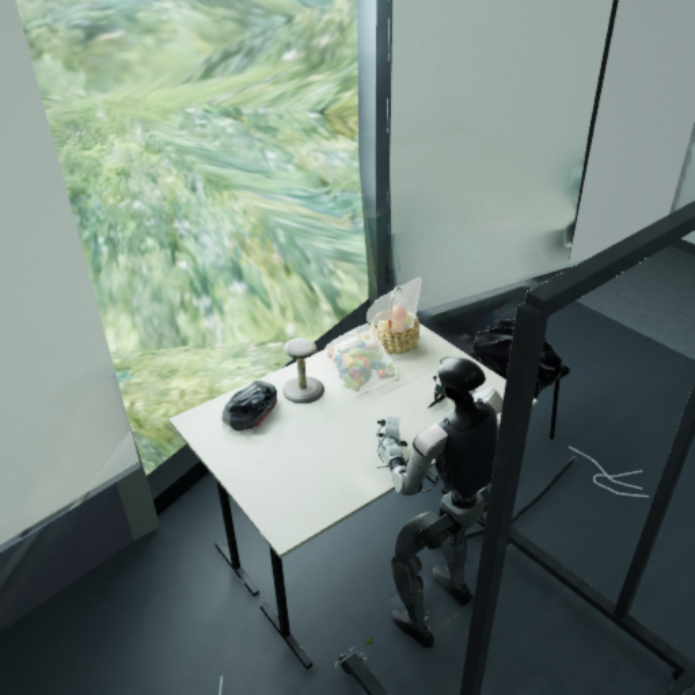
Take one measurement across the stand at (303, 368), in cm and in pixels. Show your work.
Real size ≈ 25.9 cm
Edge pixels: (303, 339), (303, 404)
Apparent size = 404 − 339 = 65 px
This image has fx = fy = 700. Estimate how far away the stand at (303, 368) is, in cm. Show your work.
Distance = focal length × real size / apparent size = 700 × 25.9 / 65 = 278.9 cm
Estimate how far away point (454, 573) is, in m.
2.843
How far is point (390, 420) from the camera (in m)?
2.469
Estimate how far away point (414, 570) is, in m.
2.566
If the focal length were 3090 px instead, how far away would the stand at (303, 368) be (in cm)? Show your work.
Distance = focal length × real size / apparent size = 3090 × 25.9 / 65 = 1231.2 cm
